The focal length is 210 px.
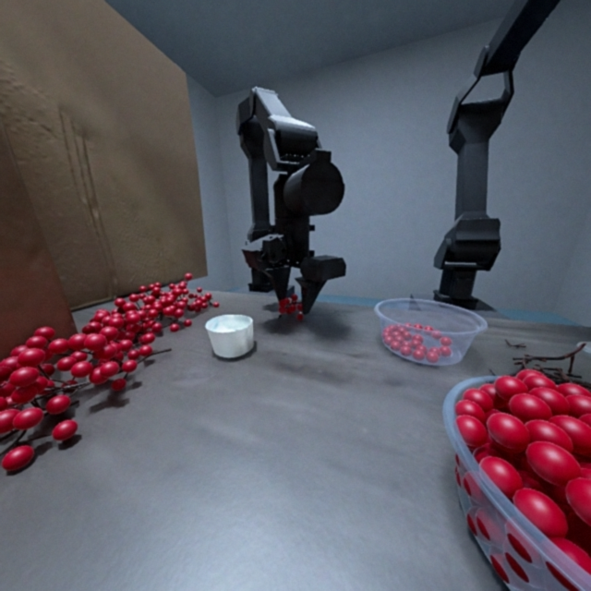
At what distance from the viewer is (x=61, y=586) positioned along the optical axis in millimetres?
94

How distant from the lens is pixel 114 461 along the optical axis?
0.146 metres

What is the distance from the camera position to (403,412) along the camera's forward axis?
0.181 m

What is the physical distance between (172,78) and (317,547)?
953mm

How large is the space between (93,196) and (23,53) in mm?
211

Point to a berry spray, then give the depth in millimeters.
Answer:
(155,311), 325 millimeters

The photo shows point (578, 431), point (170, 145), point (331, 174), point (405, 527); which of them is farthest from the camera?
point (170, 145)

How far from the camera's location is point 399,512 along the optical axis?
0.116 m

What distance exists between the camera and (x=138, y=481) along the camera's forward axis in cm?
13.3

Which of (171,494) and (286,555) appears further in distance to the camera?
(171,494)

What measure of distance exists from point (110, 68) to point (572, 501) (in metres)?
0.836

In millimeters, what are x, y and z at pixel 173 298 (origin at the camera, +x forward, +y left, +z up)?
(371, 217, -6)

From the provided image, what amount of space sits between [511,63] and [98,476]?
722 mm

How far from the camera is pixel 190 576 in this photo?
9.6cm

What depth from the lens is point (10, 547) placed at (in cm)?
10.6

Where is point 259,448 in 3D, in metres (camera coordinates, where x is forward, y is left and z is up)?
(0.153, 0.027, -0.112)

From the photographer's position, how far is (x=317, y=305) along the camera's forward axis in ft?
1.482

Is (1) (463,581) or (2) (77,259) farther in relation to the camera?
(2) (77,259)
